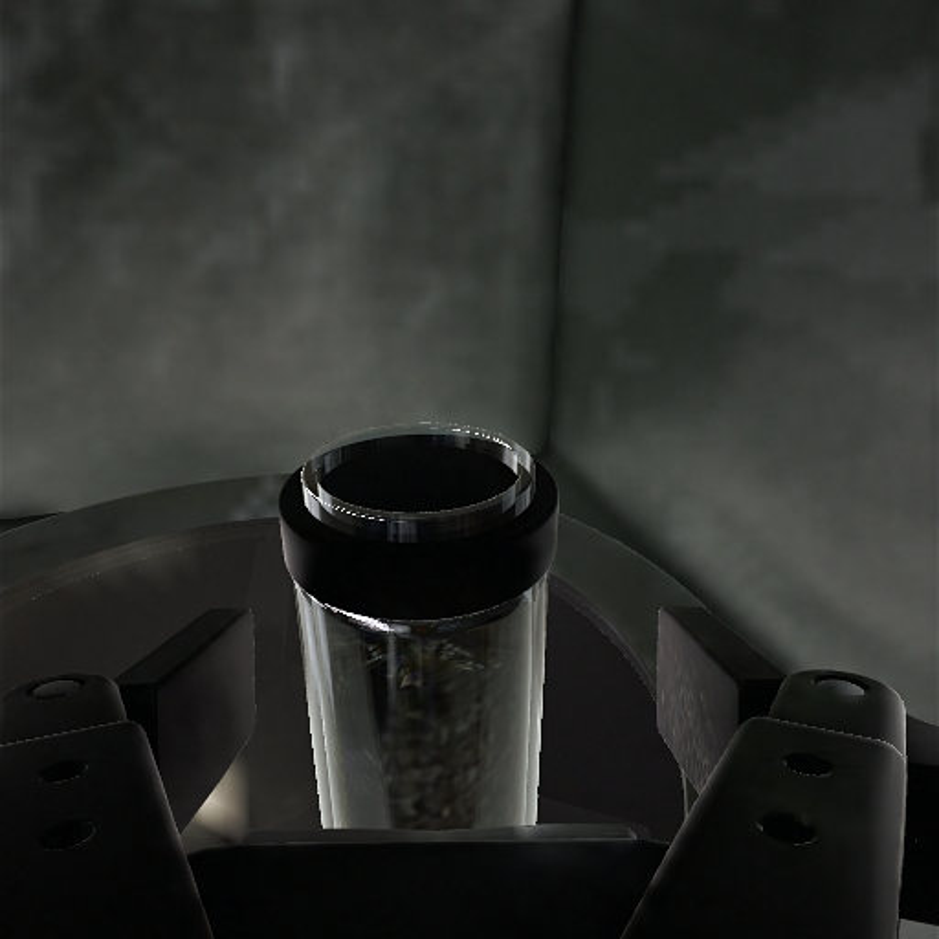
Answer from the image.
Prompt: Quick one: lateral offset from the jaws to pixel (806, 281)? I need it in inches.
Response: 3.8 inches right

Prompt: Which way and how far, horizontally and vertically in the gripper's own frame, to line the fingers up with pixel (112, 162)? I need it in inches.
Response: 5.3 inches left, then 5.4 inches up

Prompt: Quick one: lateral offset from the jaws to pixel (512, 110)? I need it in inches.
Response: 0.8 inches right

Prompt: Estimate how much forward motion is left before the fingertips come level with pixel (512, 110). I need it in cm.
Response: 20.4 centimetres

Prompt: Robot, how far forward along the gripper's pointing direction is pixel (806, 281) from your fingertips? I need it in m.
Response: 0.083 metres

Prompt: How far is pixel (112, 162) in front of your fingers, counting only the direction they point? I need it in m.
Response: 0.165 metres

